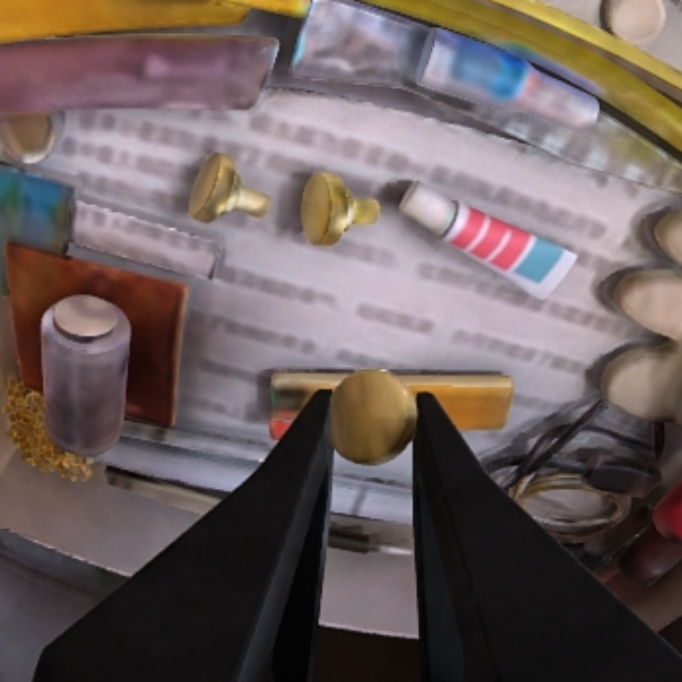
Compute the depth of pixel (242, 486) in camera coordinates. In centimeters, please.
7.2
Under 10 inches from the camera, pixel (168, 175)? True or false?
True
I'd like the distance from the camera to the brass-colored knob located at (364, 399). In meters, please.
0.099
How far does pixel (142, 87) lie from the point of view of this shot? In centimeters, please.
11.2
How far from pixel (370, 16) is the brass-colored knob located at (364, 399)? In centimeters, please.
7.7
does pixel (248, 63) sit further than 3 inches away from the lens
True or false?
True
